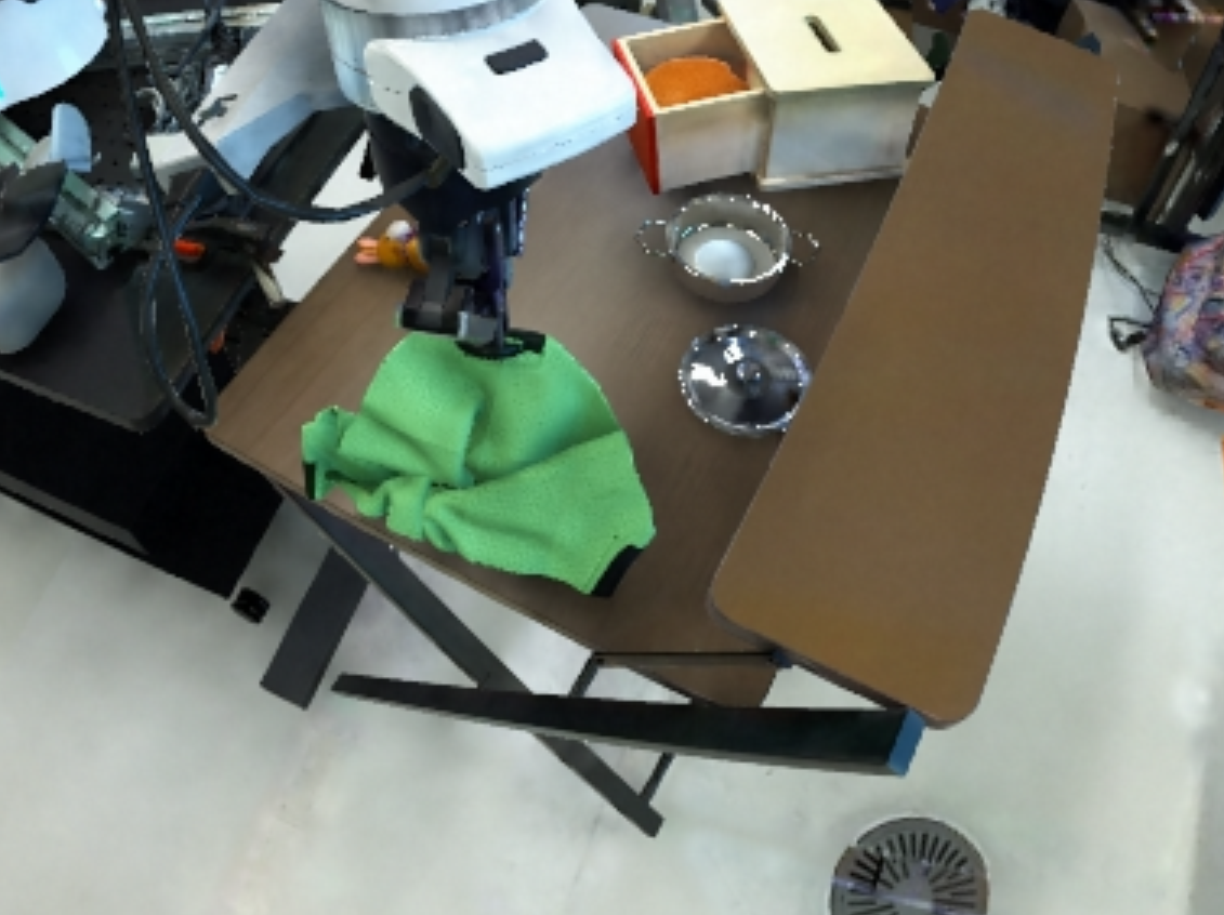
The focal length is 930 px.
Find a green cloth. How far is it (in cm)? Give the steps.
Location: (488, 459)
Opposite edges: (363, 393), (648, 500)
Size in pixels = √((648 - 363)² + (500 - 393)²) = 304 px
True size ≈ 17.0 cm
Distance from the camera = focal length × true size / size in pixels = 930 × 17.0 / 304 = 52.0 cm
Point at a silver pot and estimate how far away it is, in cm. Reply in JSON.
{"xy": [738, 257], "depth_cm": 72.7}
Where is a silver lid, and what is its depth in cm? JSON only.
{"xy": [728, 371], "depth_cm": 66.2}
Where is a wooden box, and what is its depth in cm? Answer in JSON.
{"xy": [800, 124], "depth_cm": 71.8}
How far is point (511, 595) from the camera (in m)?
0.581
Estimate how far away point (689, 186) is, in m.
0.777
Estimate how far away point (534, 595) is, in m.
0.580
